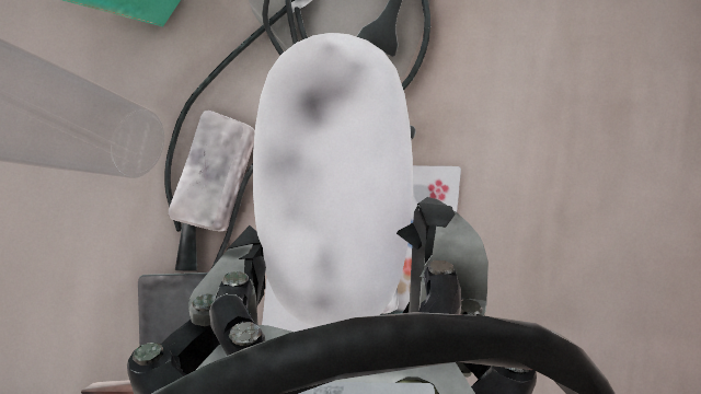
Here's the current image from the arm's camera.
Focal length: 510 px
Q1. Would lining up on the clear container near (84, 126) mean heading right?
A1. No

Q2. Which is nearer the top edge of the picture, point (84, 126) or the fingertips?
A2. Point (84, 126)

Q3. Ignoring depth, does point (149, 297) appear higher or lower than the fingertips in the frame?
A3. Lower

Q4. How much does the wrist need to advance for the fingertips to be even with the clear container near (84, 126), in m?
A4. Around 0.179 meters

